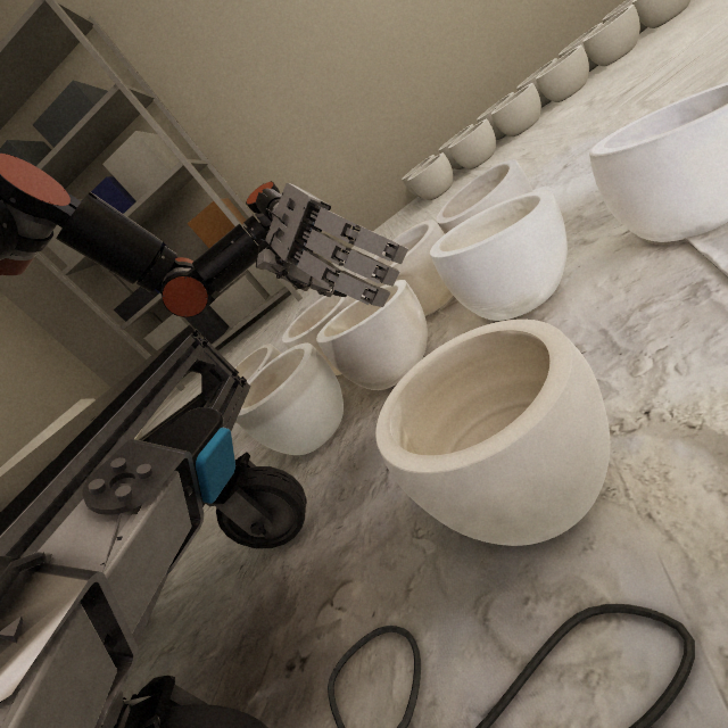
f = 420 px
Depth check: is the white pot at [490, 274] in front of the white rounded container at [516, 411] from the camera's point of view? (Y/N) N
I want to know how far the white rounded container at [516, 411] is from the black power cord at [531, 666]. Measure in centimeters. Just the number. 26.5
For the spot at [503, 366] and the black power cord at [531, 666], which is farther from the camera? spot at [503, 366]
What depth does the camera see the spot at [538, 261] at? Measure in centimeters. Just the number. 67.6
Checking: how far is the spot at [505, 280] from the white pot at [490, 274]? Measure in centimeters. Just the number. 2.6
